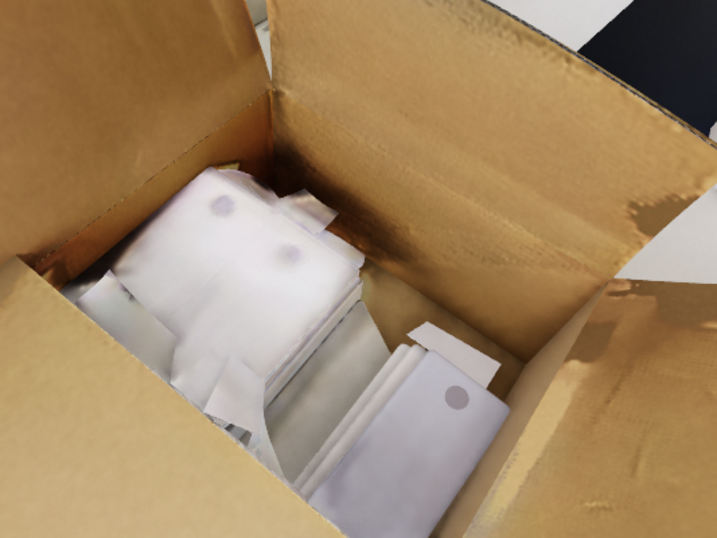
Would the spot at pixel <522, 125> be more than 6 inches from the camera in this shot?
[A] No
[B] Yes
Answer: [B]
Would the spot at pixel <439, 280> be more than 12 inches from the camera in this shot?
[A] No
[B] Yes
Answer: [B]
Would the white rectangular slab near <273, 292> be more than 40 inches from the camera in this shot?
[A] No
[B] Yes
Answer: [A]
